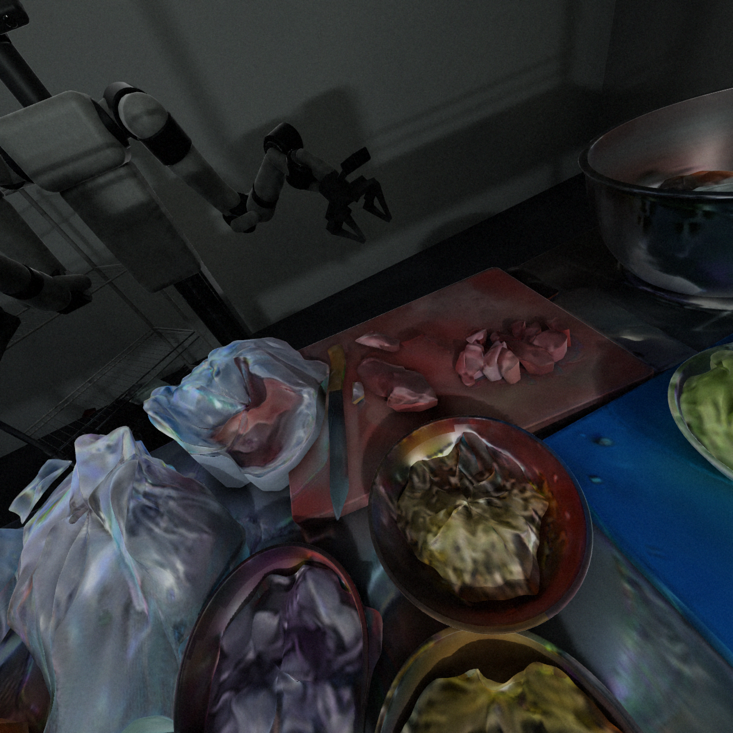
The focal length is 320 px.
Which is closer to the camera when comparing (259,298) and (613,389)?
(613,389)

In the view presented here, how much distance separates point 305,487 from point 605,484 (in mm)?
309

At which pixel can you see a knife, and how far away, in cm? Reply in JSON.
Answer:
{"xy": [335, 488], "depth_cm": 36.7}

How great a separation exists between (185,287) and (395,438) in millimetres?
961

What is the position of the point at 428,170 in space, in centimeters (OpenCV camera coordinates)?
(42.0, -133.7, 216.0)

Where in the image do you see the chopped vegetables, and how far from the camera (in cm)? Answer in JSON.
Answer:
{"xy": [443, 508], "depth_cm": 29.5}

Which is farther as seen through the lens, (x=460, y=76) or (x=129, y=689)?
(x=460, y=76)

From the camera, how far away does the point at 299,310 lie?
94.34 inches

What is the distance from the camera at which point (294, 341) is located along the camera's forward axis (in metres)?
2.13

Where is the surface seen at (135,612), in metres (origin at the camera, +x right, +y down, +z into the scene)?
(-0.220, 0.234, 0.301)

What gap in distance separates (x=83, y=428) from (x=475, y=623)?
1.61m

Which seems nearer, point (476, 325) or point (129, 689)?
point (129, 689)

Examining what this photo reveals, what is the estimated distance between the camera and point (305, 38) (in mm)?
1584

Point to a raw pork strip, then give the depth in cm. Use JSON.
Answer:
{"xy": [370, 338], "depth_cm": 52.4}

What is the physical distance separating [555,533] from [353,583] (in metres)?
0.18

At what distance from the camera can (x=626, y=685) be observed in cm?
22.2

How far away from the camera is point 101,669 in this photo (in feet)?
0.93

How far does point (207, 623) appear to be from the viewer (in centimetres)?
29.1

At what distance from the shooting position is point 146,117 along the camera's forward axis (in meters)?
0.62

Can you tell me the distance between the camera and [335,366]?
1.671 feet
